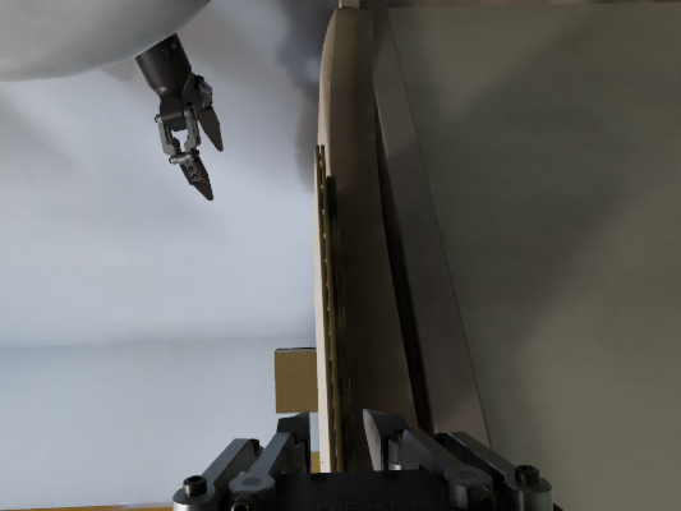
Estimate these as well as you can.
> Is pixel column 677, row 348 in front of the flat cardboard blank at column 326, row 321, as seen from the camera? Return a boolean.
False
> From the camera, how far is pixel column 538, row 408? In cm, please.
About 32.5 cm
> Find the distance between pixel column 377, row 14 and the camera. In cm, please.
About 59.0 cm
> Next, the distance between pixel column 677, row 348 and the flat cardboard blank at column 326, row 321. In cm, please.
About 27.4 cm
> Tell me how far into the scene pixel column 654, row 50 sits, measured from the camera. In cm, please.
About 58.1 cm
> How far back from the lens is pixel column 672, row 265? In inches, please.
About 15.7 in
